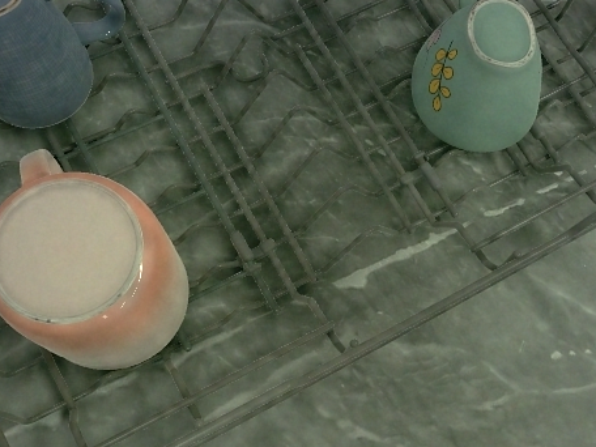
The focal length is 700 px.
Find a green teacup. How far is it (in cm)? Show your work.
Location: (488, 75)
Endpoints: (411, 75), (541, 75)
Size in pixels = 541 − 411 = 130 px
True size ≈ 8.3 cm
Distance from the camera = focal length × true size / size in pixels = 700 × 8.3 / 130 = 44.7 cm
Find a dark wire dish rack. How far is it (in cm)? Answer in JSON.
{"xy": [516, 260], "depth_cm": 36.9}
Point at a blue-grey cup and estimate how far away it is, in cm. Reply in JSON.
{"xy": [39, 42], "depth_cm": 37.7}
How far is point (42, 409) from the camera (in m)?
0.398
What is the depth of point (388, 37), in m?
0.498
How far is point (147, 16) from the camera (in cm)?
47.8
